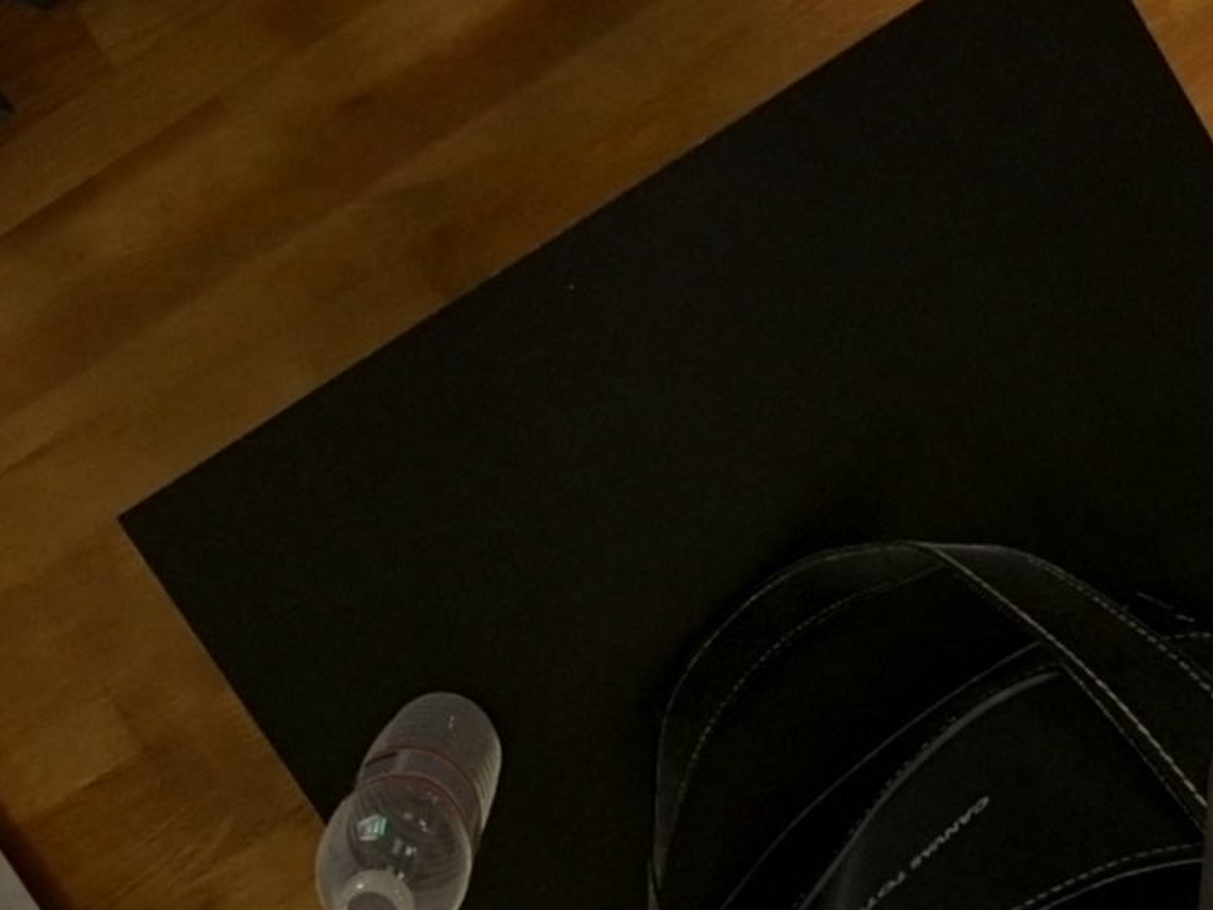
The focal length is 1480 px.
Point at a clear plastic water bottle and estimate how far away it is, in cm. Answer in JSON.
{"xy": [392, 884], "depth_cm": 56.5}
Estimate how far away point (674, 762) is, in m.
0.697
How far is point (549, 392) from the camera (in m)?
0.728
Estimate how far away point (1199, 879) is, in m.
0.531
